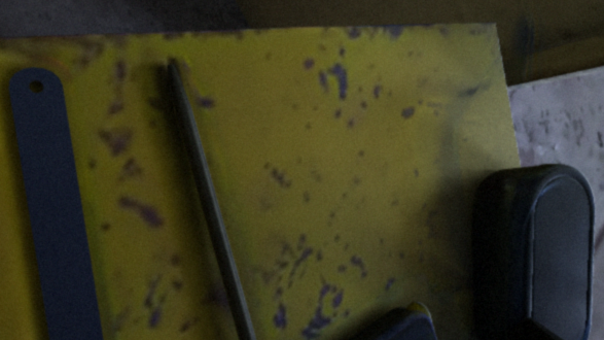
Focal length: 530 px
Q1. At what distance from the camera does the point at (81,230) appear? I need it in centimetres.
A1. 16.9 centimeters

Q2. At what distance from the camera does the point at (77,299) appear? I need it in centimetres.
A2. 16.7 centimeters

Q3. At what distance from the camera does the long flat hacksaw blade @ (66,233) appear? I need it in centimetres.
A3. 16.7 centimeters

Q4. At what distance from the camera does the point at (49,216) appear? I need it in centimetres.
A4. 16.5 centimeters

